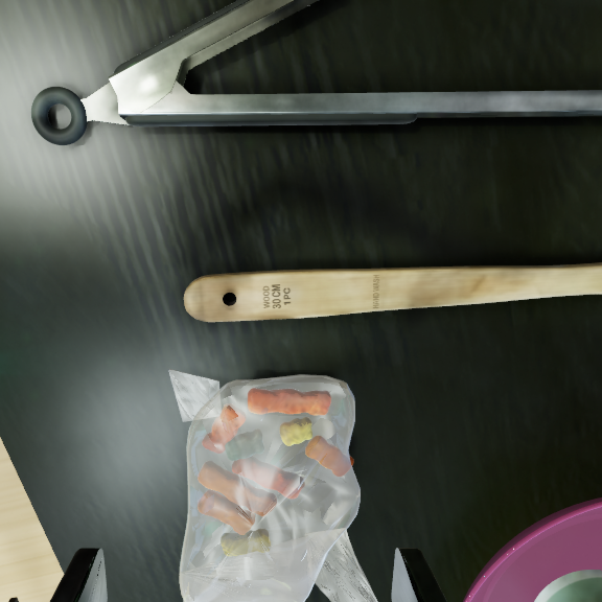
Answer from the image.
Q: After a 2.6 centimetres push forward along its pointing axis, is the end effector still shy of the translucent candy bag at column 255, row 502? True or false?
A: true
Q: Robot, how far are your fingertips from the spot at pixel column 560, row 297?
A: about 18.4 centimetres
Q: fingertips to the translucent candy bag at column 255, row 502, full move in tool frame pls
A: 0.3 centimetres to the right, 2.6 centimetres down and 5.5 centimetres forward
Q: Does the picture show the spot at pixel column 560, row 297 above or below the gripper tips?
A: above
